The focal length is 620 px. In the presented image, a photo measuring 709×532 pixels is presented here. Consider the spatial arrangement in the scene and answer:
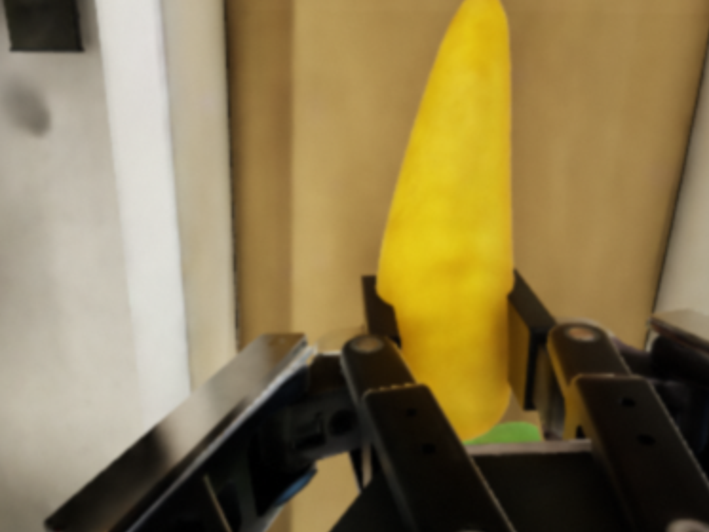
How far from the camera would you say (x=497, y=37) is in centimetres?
13.8

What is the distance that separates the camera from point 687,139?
21.5 centimetres

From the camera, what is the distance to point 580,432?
104mm

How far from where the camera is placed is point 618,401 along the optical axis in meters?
0.098

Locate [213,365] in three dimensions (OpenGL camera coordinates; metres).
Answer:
(-0.039, -0.028, -0.167)

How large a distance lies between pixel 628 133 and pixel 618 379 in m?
0.128

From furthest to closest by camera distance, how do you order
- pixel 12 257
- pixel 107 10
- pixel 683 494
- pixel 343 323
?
pixel 12 257
pixel 343 323
pixel 107 10
pixel 683 494

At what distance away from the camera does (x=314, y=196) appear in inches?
7.69

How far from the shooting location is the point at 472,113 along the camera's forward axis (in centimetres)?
13.9

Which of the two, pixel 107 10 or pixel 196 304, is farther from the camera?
pixel 196 304

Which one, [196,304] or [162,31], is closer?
[162,31]

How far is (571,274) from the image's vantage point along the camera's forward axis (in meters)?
0.219

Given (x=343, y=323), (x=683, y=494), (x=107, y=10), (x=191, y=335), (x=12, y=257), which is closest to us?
(x=683, y=494)

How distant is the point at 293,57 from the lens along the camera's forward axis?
0.598ft

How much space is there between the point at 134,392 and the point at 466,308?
719 mm

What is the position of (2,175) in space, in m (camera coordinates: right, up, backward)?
(-0.398, 0.102, -0.675)

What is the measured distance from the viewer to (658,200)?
21.9 cm

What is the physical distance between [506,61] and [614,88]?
7.7 cm

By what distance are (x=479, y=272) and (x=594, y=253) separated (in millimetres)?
90

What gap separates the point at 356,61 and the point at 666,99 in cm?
10.2

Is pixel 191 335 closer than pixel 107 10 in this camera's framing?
No

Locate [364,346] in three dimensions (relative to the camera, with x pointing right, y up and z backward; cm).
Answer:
(0.2, -1.6, -12.4)

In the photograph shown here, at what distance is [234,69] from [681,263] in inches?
6.32
